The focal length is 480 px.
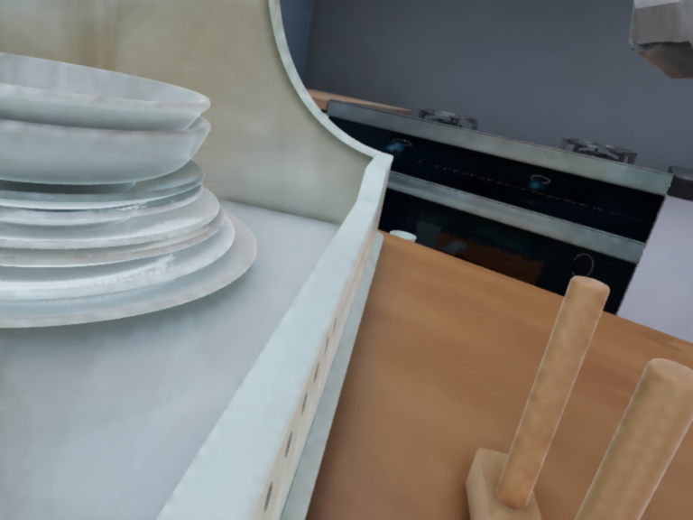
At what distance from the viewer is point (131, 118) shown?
19.2cm

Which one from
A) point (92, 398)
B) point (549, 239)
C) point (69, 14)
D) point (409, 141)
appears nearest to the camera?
point (92, 398)

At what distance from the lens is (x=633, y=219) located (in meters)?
1.08

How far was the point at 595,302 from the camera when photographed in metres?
0.11

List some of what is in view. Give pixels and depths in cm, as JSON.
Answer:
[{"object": "wooden plate rack", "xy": [491, 482], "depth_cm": 14.4}]

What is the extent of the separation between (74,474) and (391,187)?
1.28 m

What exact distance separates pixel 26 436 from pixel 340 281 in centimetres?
10.8

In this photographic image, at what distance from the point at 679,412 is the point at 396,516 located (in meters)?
0.10

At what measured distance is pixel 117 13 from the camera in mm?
382

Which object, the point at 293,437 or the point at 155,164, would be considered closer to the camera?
the point at 293,437

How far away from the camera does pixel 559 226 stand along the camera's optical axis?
115.4 cm

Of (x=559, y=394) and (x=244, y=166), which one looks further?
(x=244, y=166)

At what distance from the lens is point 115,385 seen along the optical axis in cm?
17.2

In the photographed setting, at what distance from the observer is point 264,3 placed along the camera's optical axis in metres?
0.36

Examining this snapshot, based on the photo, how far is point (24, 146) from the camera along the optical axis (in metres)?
0.17

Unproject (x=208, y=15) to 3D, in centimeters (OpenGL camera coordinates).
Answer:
(-10.6, 18.9, -37.3)

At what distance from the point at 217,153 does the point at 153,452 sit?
303 mm

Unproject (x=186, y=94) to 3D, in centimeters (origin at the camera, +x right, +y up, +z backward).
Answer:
(-9.0, 9.4, -27.2)
